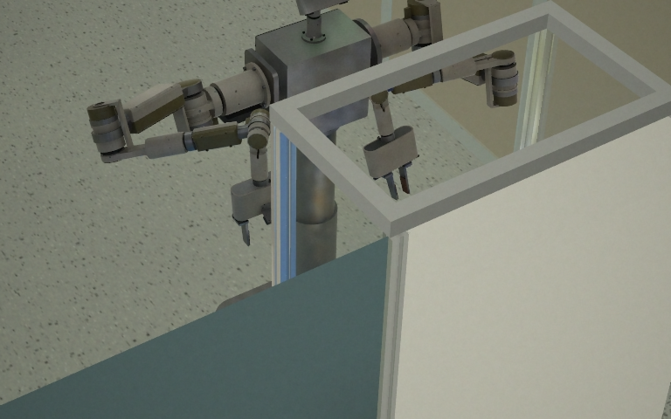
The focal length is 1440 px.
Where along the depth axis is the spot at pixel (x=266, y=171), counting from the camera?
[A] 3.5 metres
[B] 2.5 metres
A

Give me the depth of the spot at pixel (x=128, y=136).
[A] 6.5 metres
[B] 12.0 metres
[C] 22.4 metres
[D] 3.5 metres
D

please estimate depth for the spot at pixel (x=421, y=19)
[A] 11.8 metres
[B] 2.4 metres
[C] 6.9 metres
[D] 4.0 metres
D

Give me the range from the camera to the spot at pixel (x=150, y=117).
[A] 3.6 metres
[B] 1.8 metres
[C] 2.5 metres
A

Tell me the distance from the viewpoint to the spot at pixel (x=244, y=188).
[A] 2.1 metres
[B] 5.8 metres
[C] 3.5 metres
C

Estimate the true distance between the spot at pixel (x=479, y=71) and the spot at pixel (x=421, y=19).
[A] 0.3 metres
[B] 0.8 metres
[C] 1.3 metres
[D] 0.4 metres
A

